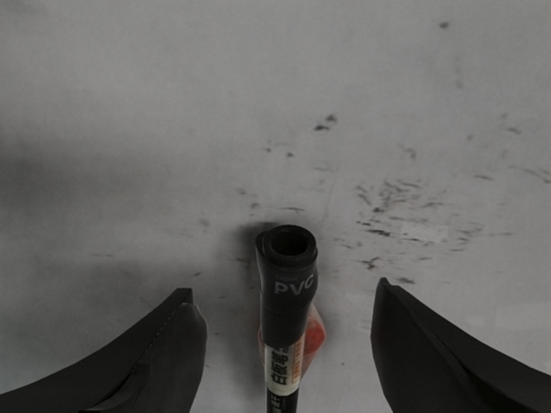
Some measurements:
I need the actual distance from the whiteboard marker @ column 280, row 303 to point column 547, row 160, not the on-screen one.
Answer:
I'd say 3.9 inches.
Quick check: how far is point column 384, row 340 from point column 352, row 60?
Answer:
It's about 3.0 inches.
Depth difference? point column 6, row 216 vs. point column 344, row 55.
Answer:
Point column 6, row 216 sits 1.4 inches further back.
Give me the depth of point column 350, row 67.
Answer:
About 4.6 inches from the camera.
